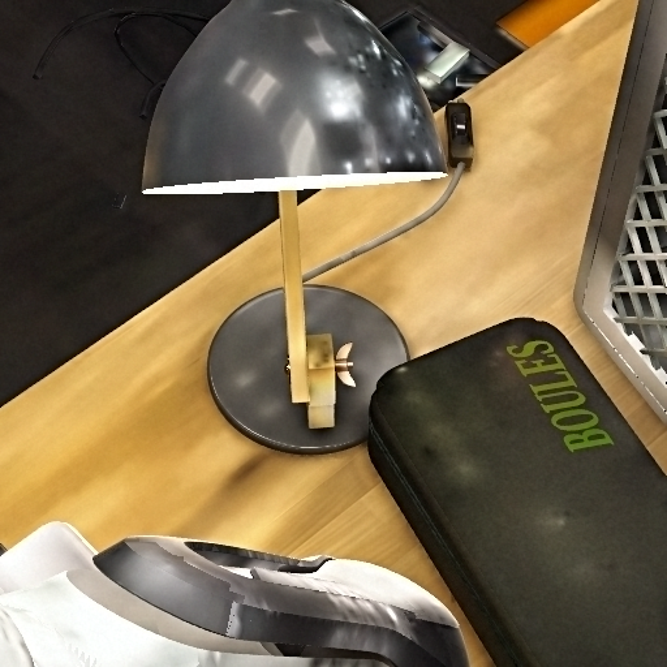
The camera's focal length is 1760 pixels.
**Tell me the distance from the camera to the desk lamp cable at (x=344, y=258). Round it.**
around 4 feet

**Need depth of point (x=199, y=201) from the camera. Round it.**
around 8 feet

**From where the camera stands, is point (x=293, y=304) or point (x=381, y=181) closer?**
point (x=381, y=181)

**I'd like the distance from the camera to point (x=596, y=653). Round it.**
around 4 feet

**Point (x=158, y=525): more than 7 feet from the lens or not?**
nope

**Is point (x=582, y=26) at less than 10 feet from the camera?**
yep

**Please tell me the depth of point (x=121, y=317) as seen from the camera. Round it.**
around 7 feet

**Based on this photo, what's the distance between point (x=381, y=181) and point (x=293, y=304)? Round it.**
around 1 foot

